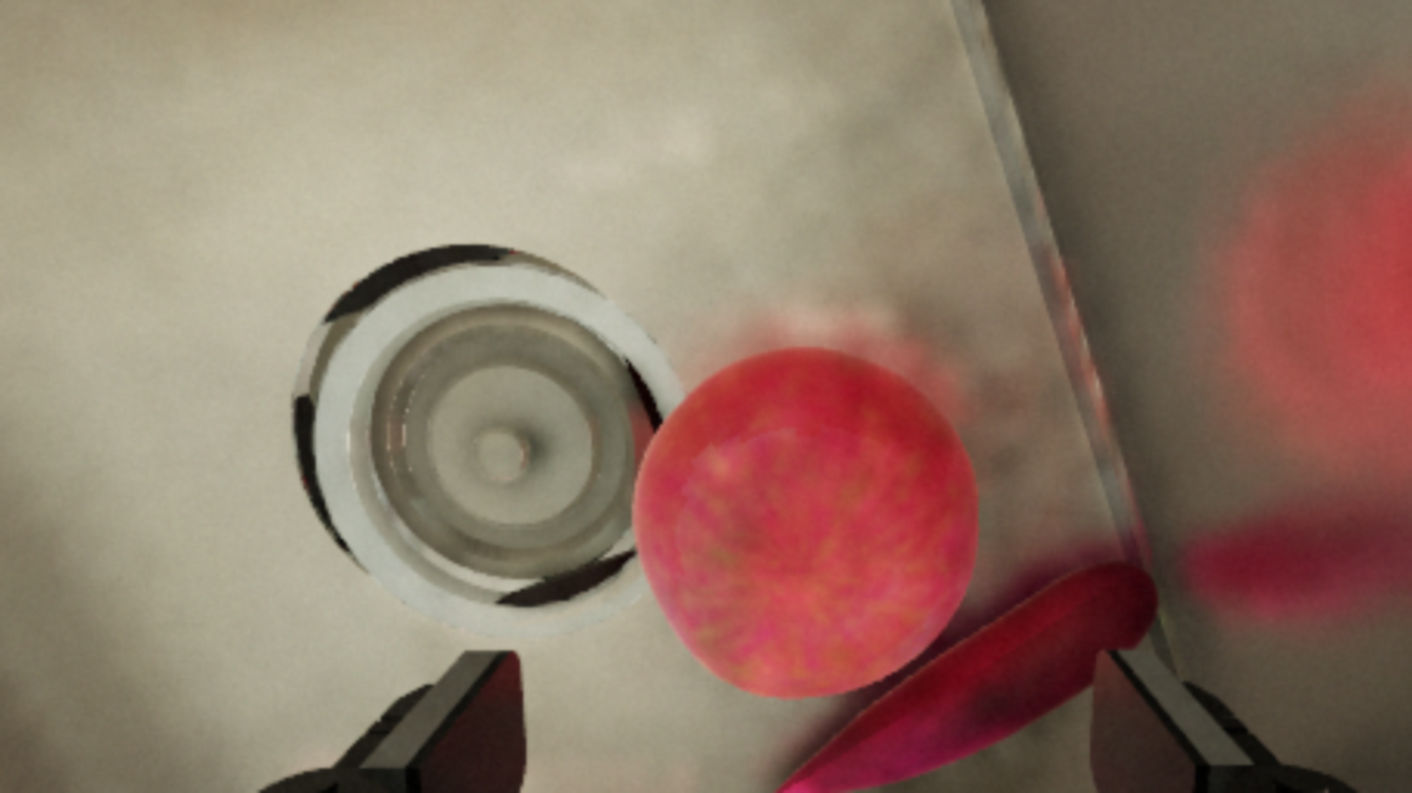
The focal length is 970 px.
1. How wide is the red fruit located at x=744, y=503, so I know how far to open the claw?
approximately 81 mm
2. Between the red fruit located at x=744, y=503 and the sink strainer, which is nearer the lens?
the red fruit
3. how far away is the dark red elongated vegetable from the camera in this shot
approximately 264 mm
